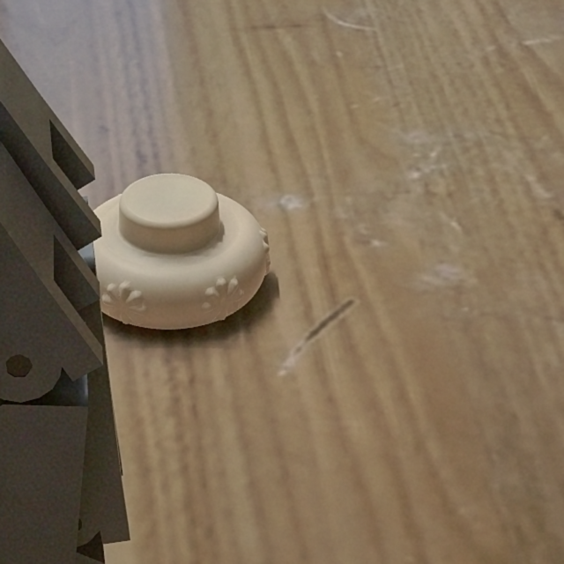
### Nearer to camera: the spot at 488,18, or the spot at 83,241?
The spot at 83,241 is in front.

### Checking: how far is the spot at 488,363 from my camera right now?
Depth: 57.5 cm.

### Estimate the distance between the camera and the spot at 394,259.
61.3 cm or so.

